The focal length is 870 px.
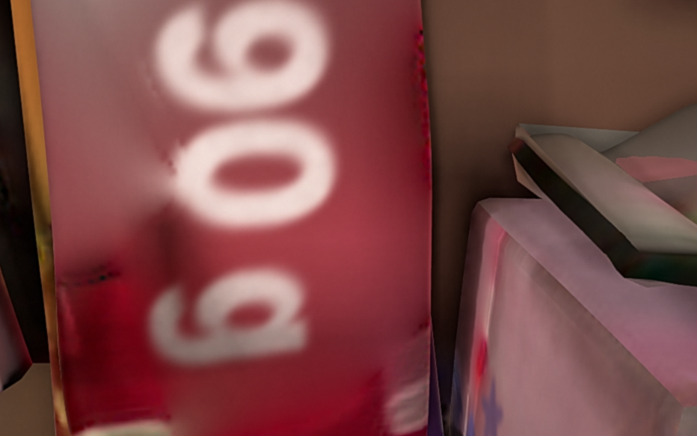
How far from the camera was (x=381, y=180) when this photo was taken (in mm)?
170

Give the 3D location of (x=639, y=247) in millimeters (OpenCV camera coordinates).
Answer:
(41, 4, 123)

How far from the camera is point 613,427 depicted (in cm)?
12.2

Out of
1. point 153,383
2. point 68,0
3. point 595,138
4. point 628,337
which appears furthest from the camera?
point 595,138

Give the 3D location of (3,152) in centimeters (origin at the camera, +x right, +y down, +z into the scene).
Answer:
(-6.9, -1.3, 17.2)

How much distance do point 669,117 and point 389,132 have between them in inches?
2.88

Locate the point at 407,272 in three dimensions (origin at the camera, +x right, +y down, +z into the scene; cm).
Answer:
(1.2, 1.1, 17.7)

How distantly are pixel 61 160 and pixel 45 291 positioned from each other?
30 millimetres

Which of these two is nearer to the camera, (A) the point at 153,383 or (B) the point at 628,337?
(B) the point at 628,337

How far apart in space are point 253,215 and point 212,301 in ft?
0.06

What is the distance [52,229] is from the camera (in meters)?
0.16

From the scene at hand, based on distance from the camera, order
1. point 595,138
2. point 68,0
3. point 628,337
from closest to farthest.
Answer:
1. point 628,337
2. point 68,0
3. point 595,138

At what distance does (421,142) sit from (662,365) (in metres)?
0.07

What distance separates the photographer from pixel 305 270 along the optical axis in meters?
0.17

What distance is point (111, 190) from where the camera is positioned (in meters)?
0.16

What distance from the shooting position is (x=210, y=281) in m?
0.17

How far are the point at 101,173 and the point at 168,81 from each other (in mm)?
21

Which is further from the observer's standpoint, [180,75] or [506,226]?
[506,226]

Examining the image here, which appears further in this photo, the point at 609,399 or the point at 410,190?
the point at 410,190

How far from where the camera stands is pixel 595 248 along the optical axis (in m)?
0.16

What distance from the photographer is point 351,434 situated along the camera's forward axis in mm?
183

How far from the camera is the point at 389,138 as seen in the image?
6.60 inches

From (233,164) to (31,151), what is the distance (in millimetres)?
39
